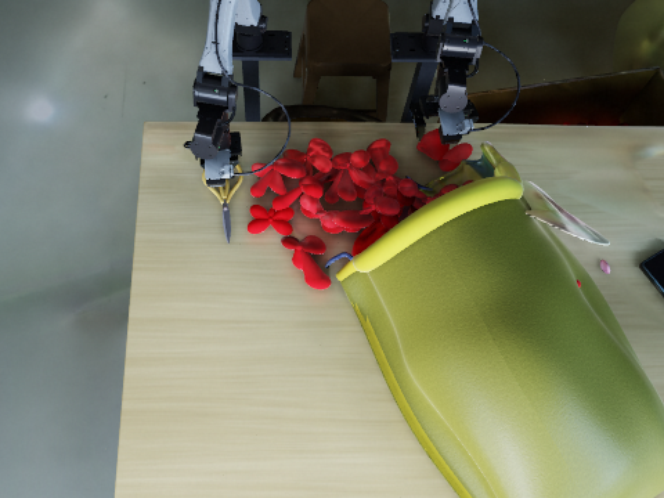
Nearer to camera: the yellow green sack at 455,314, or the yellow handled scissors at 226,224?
yellow green sack
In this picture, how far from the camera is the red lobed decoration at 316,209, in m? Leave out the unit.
1.69
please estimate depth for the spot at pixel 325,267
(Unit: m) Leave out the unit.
1.68
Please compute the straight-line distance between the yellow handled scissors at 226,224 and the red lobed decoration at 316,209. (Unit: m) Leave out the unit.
0.21
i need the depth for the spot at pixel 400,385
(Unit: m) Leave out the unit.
1.59
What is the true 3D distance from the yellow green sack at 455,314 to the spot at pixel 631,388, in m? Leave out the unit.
0.35
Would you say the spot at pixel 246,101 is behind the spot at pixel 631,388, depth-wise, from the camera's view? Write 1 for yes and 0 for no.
1
